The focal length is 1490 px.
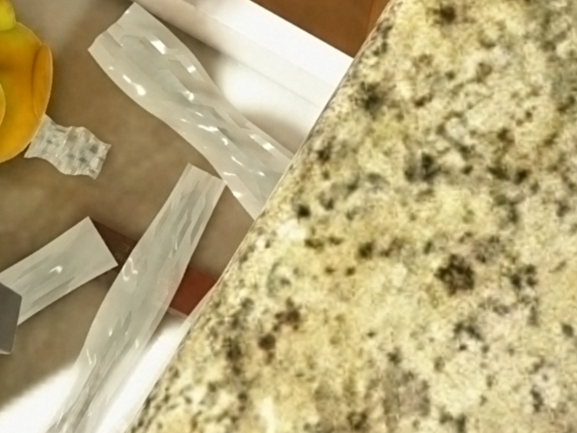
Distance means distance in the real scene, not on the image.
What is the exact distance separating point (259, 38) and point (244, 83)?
0.05 meters

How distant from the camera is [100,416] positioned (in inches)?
28.56

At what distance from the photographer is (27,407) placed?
0.73 m

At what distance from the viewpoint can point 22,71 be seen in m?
0.72

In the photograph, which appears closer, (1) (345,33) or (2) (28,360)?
(2) (28,360)

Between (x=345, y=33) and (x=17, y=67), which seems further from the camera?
(x=345, y=33)

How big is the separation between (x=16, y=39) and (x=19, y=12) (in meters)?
0.05

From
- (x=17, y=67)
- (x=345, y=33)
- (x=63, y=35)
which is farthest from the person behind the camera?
(x=345, y=33)

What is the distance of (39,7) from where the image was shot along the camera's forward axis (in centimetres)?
76.5

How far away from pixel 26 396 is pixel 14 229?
3.29 inches

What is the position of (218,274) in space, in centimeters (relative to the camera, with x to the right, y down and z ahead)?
(-3.5, 2.8, 73.9)

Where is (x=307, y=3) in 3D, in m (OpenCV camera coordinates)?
(0.014, -0.157, 1.104)

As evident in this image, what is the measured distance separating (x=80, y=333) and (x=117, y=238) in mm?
50

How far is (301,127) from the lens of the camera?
0.75 metres

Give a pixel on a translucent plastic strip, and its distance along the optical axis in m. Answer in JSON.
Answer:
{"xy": [105, 370], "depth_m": 0.721}

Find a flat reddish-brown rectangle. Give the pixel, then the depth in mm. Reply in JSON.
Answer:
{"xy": [196, 285], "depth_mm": 733}

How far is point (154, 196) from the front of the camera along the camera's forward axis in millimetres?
746

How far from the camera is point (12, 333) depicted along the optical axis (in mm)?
653

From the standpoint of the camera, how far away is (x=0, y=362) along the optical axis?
2.396 ft
